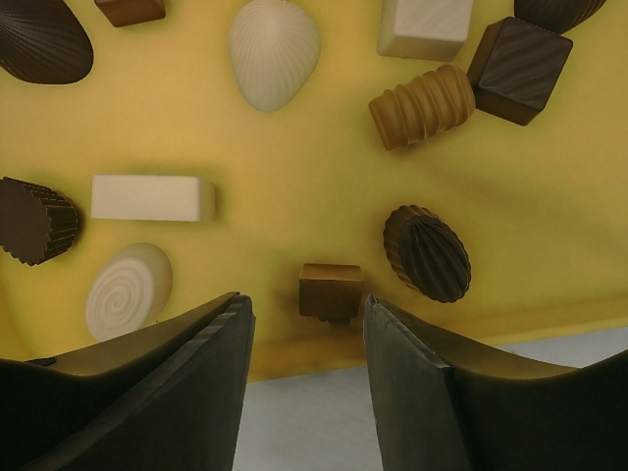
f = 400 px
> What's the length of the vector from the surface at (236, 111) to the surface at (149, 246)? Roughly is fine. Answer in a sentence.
Between the surface at (236, 111) and the surface at (149, 246), the distance is 6 cm.
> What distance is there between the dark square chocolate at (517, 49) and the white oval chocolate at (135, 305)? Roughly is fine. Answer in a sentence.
Going straight from the dark square chocolate at (517, 49) to the white oval chocolate at (135, 305) covers 15 cm.
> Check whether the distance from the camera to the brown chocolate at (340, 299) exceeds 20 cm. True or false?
false
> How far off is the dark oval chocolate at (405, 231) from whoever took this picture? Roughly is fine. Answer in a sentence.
The dark oval chocolate at (405, 231) lies at roughly 13 cm from the camera.
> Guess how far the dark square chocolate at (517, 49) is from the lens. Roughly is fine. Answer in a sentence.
The camera is separated from the dark square chocolate at (517, 49) by 13 cm.
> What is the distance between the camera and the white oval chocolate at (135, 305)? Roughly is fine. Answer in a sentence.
The depth of the white oval chocolate at (135, 305) is 14 cm.
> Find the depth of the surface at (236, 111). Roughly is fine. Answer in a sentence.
The surface at (236, 111) has a depth from the camera of 14 cm.
